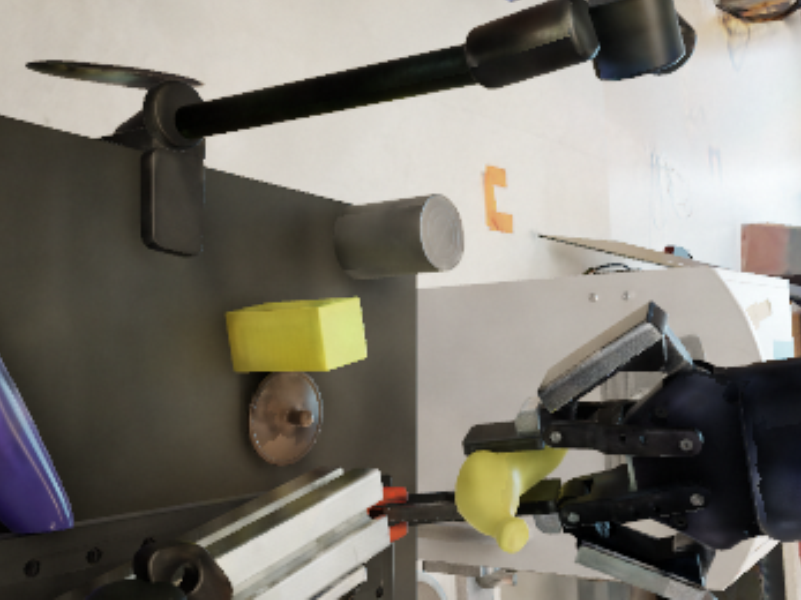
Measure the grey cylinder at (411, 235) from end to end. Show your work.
Actual size ≈ 7.4 cm
Endpoints: (332, 243), (463, 230)
Size in the image = √((463 - 332)² + (243 - 230)²) = 132 px
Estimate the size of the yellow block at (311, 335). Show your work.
Actual size ≈ 6.8 cm
Endpoints: (228, 341), (364, 332)
Size in the image = √((364 - 228)² + (341 - 332)²) = 136 px
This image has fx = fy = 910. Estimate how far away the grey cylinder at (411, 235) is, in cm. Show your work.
Depth = focal length · actual size / size in the image = 910 · 7.4 / 132 = 51.0 cm
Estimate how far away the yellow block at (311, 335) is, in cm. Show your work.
Depth = focal length · actual size / size in the image = 910 · 6.8 / 136 = 45.5 cm
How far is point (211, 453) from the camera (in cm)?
43.1
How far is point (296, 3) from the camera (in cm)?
156.5
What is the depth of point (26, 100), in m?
1.125
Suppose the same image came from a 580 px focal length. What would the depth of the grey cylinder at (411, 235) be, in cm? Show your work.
Depth = focal length · actual size / size in the image = 580 · 7.4 / 132 = 32.5 cm
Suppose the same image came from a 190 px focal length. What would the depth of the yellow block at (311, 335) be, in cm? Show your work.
Depth = focal length · actual size / size in the image = 190 · 6.8 / 136 = 9.5 cm
